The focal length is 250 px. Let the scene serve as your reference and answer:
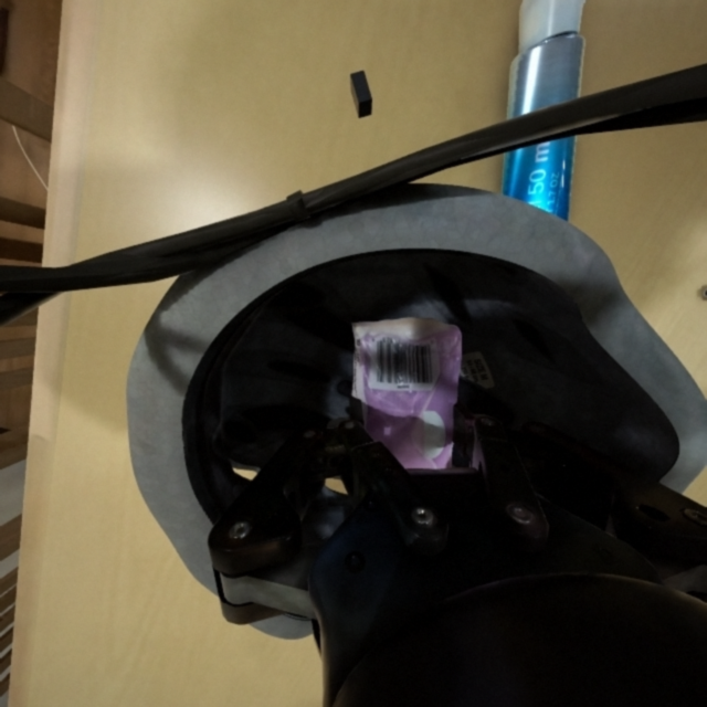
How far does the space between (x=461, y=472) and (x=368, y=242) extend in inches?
3.28

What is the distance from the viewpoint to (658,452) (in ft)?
0.382

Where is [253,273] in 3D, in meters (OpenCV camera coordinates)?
(-0.030, -0.024, 0.076)

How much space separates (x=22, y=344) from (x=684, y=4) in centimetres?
72.7

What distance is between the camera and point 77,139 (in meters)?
0.171

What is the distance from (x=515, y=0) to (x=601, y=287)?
213 mm

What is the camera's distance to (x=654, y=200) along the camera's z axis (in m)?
0.192

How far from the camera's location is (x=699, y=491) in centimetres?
26.4

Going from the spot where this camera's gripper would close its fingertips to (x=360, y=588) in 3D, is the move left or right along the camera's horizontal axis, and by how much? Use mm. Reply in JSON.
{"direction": "left", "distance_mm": 29}

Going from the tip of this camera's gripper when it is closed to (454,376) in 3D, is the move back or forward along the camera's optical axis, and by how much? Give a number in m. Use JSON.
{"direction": "back", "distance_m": 0.026}

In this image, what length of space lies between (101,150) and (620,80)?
355 millimetres

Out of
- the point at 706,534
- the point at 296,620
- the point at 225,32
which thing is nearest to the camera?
the point at 706,534

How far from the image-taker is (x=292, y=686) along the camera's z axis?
32.3 centimetres

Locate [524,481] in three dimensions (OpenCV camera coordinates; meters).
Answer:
(0.051, 0.038, 0.076)

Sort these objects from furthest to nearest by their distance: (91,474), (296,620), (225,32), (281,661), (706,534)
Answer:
(281,661)
(91,474)
(225,32)
(296,620)
(706,534)

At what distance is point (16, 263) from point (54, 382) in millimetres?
1201

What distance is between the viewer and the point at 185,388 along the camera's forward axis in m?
0.084

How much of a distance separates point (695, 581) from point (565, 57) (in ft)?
0.798

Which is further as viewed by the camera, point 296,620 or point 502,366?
point 502,366

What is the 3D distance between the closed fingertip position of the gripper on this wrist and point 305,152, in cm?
18.5

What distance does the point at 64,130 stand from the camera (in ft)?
0.555

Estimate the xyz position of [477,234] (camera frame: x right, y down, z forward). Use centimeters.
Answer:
(3.5, -3.3, 7.1)

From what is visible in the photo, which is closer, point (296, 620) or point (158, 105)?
point (296, 620)

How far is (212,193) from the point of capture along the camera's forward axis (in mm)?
181

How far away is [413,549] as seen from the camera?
0.062 metres

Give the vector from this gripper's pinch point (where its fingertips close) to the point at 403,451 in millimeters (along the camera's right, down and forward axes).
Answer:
(-1, 22, -22)

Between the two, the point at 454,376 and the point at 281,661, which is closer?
the point at 454,376
